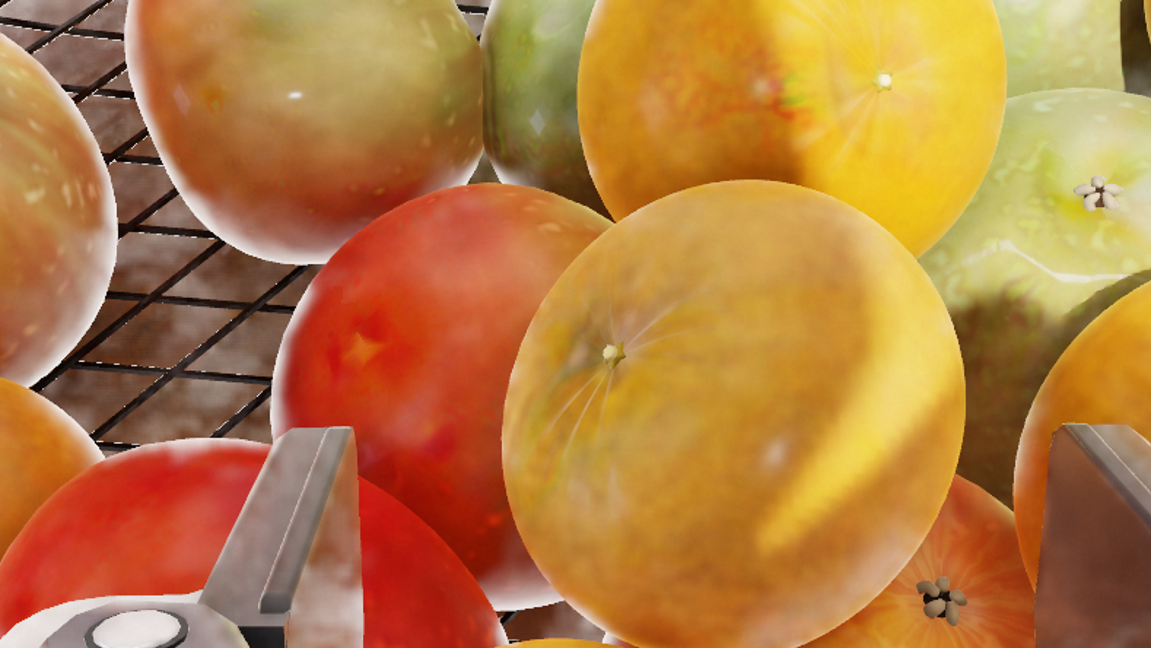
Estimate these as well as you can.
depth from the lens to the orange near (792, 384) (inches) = 6
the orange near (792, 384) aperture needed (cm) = 5
